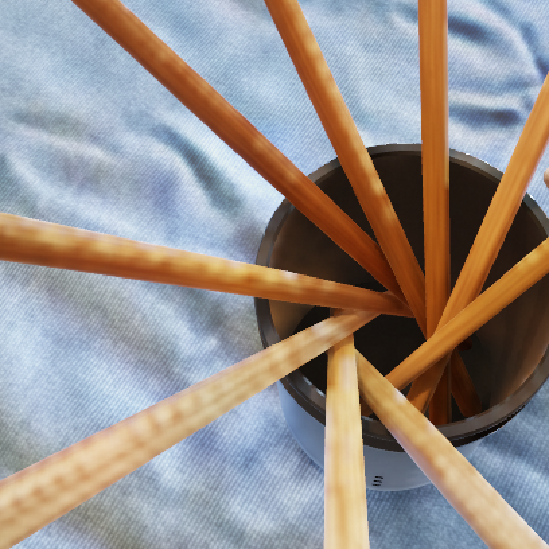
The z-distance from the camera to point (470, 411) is 28 cm.
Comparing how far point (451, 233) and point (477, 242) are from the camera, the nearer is point (477, 242).
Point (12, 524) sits 9 cm from the camera.
